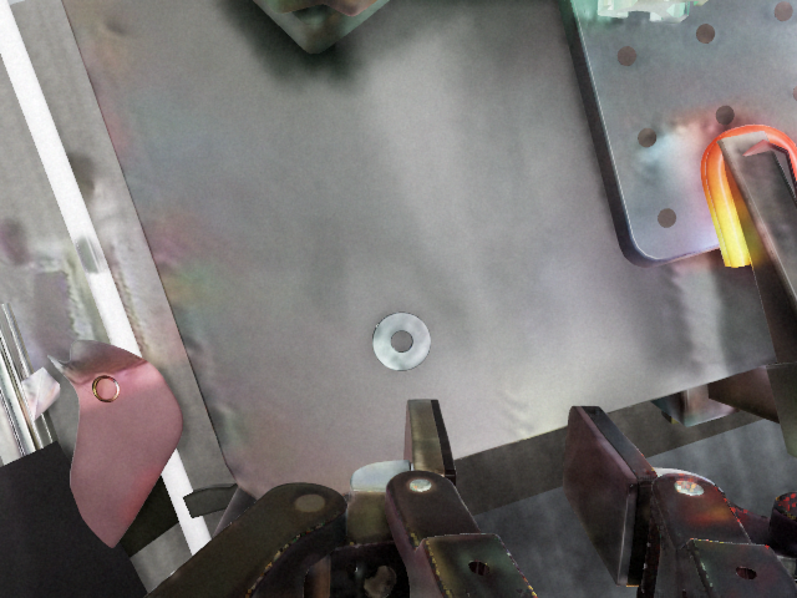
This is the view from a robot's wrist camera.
How wide do my fingers need to spread to hold the washer in meters? Format: JSON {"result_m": 0.019}
Estimate depth: the washer. Give it in meters. Format: JSON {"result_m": 0.235}
